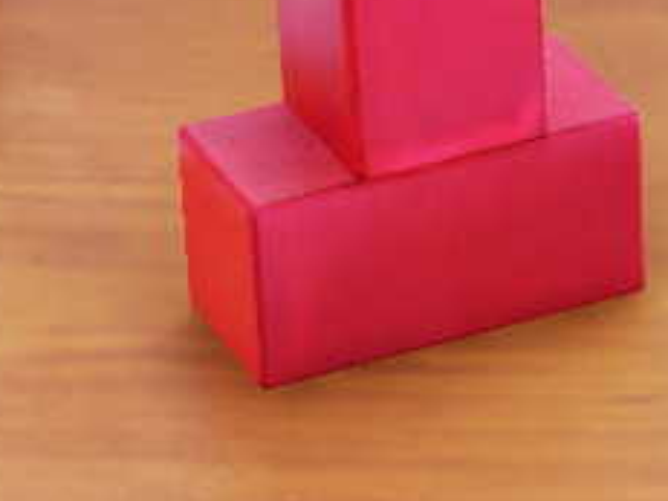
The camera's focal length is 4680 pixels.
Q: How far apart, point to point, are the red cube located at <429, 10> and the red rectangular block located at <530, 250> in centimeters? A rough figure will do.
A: Roughly 4 centimetres.
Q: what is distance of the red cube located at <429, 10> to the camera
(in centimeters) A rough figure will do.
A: Roughly 64 centimetres.
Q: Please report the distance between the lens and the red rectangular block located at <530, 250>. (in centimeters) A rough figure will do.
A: Roughly 67 centimetres.
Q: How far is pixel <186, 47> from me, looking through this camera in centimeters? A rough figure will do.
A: Roughly 76 centimetres.
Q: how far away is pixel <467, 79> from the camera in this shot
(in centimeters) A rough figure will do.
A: Roughly 65 centimetres.
